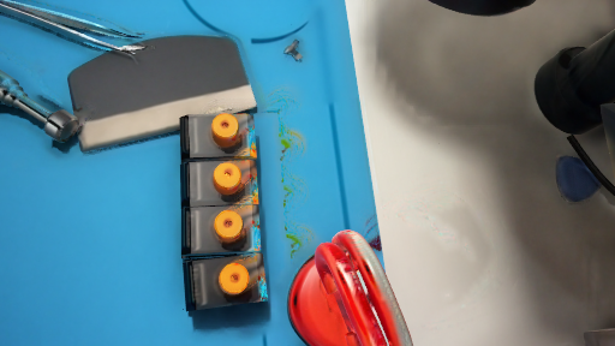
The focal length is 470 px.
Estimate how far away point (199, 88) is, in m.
0.257
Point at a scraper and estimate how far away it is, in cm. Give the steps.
Position in the image: (132, 84)
Edges: (72, 107), (243, 64)
Size in pixels = sqrt((243 - 72)^2 + (107 - 64)^2) = 176 px
Actual size: about 9.4 cm
Distance from the camera = focal length * actual size / size in pixels = 470 * 9.4 / 176 = 25.1 cm
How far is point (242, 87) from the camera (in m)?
0.261
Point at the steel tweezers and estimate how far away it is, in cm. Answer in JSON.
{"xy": [13, 7], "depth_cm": 24.5}
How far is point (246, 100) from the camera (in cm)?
25.9
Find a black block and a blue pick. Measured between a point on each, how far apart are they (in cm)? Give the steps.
Black block: pixel (224, 180), depth: about 21.3 cm
Blue pick: pixel (581, 180), depth: about 28.9 cm
Difference across the image: about 20.8 cm
Depth difference = 28.9 - 21.3 = 7.6 cm
Total distance = sqrt(difference across the image^2 + depth difference^2) = sqrt(20.8^2 + 7.6^2) = 22.1 cm
